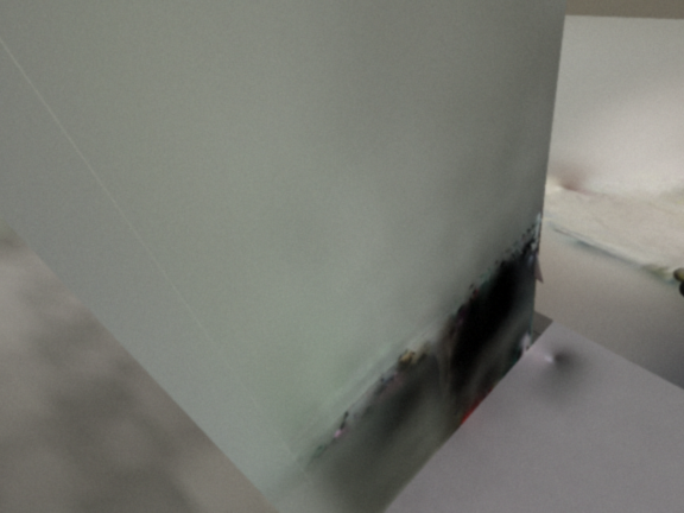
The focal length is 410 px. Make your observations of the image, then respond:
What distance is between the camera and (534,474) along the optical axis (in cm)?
197.9

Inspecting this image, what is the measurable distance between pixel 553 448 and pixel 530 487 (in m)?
0.247

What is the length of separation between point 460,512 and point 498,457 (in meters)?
0.337

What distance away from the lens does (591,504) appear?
1.824 metres

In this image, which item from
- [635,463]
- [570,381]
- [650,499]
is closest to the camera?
[650,499]

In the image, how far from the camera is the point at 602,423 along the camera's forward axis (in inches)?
81.49

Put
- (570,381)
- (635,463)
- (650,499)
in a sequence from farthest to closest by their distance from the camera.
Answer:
1. (570,381)
2. (635,463)
3. (650,499)

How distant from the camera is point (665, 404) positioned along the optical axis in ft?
6.744

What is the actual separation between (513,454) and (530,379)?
470 mm

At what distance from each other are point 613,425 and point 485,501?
806 mm

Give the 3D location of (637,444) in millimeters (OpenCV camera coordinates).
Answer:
(1508, 967, 1952)

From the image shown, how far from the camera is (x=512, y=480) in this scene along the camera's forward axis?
198.7cm

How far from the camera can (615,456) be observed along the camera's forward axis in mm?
1940

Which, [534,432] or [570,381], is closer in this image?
[534,432]

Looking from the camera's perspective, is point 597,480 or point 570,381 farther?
point 570,381

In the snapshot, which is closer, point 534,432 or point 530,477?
point 530,477

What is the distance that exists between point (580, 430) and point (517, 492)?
0.488 metres

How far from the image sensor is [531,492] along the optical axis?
6.322 feet

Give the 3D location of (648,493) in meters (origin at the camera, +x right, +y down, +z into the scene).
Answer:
(1.445, 1.120, 1.792)

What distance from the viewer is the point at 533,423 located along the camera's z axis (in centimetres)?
216.3

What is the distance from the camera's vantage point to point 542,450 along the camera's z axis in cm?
205.1

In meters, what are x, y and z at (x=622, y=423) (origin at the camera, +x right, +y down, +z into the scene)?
(1.497, 0.894, 2.043)

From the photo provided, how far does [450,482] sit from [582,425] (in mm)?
778
